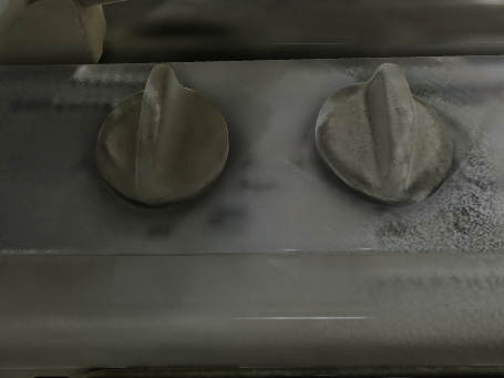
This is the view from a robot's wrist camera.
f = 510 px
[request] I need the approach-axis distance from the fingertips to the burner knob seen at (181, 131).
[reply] 108 mm
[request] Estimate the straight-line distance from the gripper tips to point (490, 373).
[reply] 146 mm
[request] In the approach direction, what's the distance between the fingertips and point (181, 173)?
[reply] 94 mm
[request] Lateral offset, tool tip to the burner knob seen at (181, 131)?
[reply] left: 23 mm
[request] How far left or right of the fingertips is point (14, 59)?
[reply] left: 107 mm
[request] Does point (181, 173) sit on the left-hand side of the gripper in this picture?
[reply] yes
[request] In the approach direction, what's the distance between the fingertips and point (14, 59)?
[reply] 168 mm
